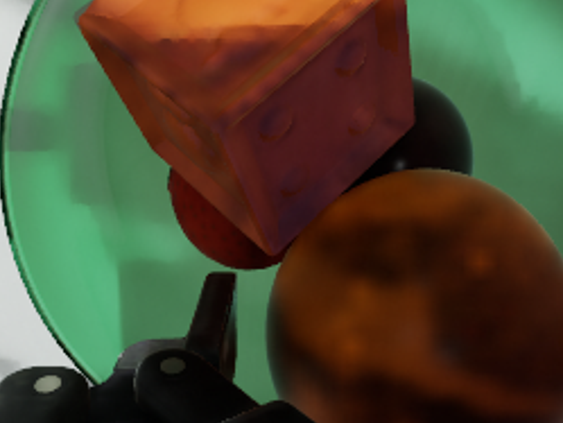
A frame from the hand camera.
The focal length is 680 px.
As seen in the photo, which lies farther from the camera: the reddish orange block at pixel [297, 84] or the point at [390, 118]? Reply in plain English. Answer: The point at [390, 118] is more distant.
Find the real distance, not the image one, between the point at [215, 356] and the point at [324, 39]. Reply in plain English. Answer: Estimated: 0.06m.
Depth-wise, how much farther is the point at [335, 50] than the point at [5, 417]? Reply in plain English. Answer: Around 0.05m, I think.
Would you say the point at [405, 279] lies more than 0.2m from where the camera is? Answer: No.
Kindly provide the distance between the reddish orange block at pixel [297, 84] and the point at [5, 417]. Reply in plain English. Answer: The distance is about 0.08m.
